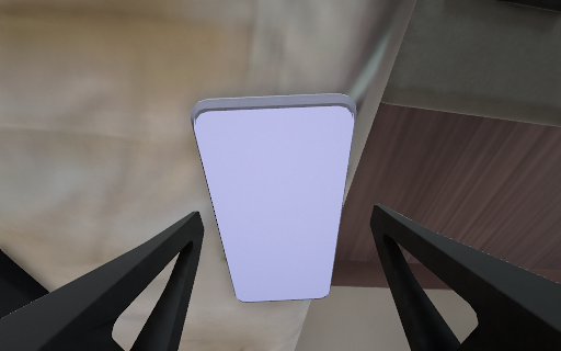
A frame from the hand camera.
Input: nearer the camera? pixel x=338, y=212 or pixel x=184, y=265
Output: pixel x=184, y=265
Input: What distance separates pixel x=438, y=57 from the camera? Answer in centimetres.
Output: 29.0 centimeters
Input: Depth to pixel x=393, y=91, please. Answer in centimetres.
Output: 31.8 centimeters
